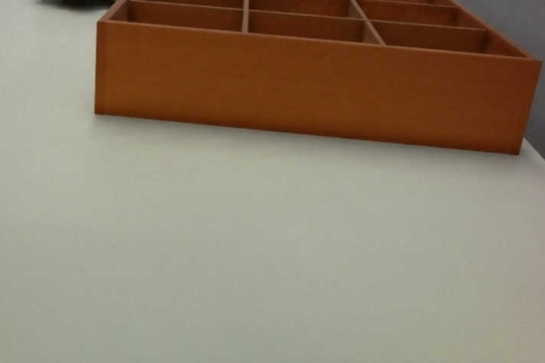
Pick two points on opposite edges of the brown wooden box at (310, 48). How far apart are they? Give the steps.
Physical size ≈ 25.8 cm
Edge pixels: (96, 28), (540, 71)
Size in the image = √((540 - 96)² + (71 - 28)²) = 446 px
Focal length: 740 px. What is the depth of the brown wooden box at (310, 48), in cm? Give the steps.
Distance from the camera = focal length × physical size / size in the image = 740 × 25.8 / 446 = 42.8 cm
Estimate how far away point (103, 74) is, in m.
0.45
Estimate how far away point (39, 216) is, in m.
0.33
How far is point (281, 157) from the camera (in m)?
0.42
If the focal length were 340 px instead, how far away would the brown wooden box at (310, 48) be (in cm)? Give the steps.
Distance from the camera = focal length × physical size / size in the image = 340 × 25.8 / 446 = 19.7 cm
